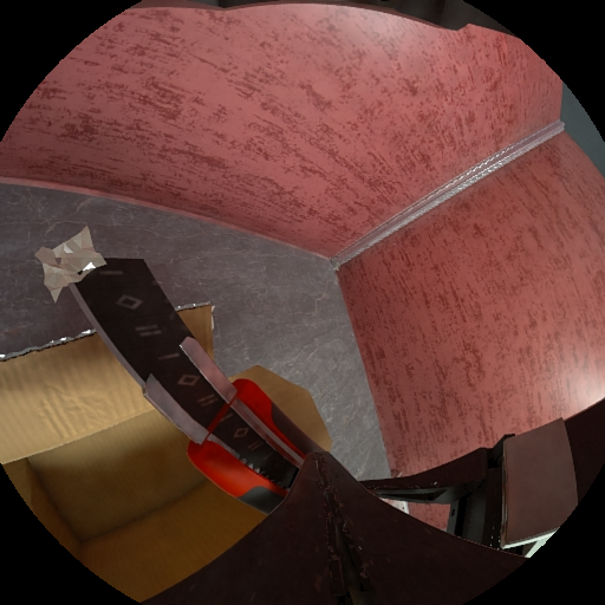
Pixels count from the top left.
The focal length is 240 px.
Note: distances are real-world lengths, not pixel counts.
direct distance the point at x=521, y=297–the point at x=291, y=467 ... 628 mm
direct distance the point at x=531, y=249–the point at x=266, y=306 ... 657 mm
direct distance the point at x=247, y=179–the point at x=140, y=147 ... 212 mm
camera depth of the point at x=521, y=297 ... 394 mm
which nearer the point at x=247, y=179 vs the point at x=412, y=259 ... The point at x=247, y=179
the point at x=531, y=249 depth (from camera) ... 375 mm
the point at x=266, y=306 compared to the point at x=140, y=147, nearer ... The point at x=140, y=147
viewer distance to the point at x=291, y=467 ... 70 mm
